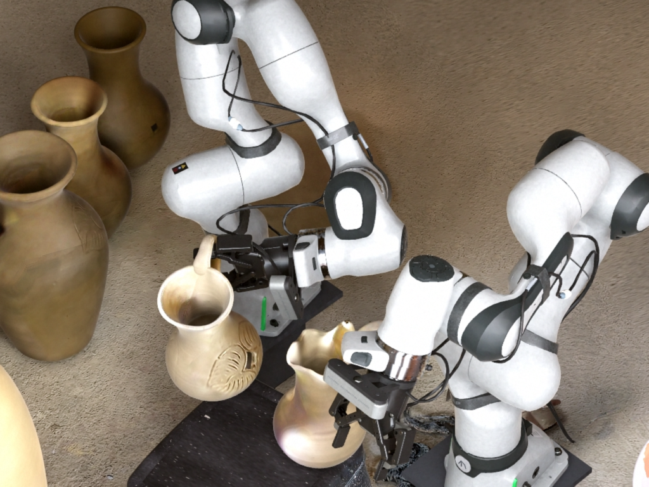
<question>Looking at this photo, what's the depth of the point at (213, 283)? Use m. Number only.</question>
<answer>4.34</answer>
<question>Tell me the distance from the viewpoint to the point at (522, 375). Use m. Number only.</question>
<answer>4.14</answer>
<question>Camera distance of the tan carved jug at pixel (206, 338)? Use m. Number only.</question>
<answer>4.34</answer>
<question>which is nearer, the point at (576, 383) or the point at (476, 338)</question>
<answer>point at (476, 338)</answer>
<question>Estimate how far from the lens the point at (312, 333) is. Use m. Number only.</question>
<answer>4.29</answer>
